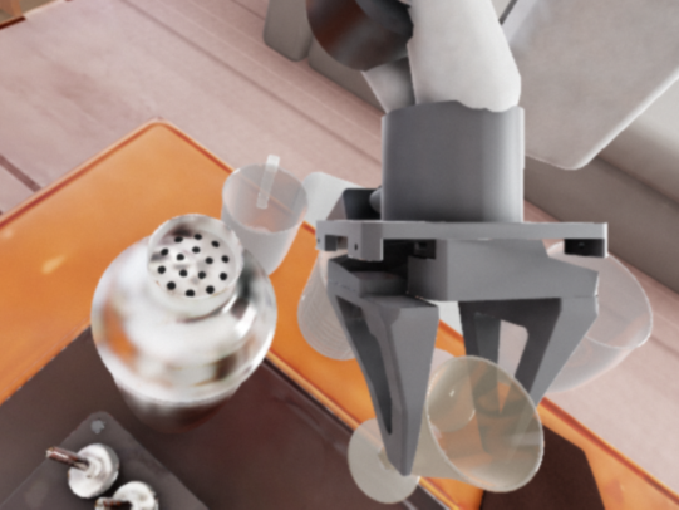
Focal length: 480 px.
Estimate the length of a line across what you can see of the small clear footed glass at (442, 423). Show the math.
Actual span ≈ 4.1 cm
Endpoints: (437, 367), (448, 478)
Span in the image = √((448 - 437)² + (478 - 367)²) = 112 px
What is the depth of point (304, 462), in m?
0.37
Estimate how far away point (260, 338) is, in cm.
21.9
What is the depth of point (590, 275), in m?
0.18
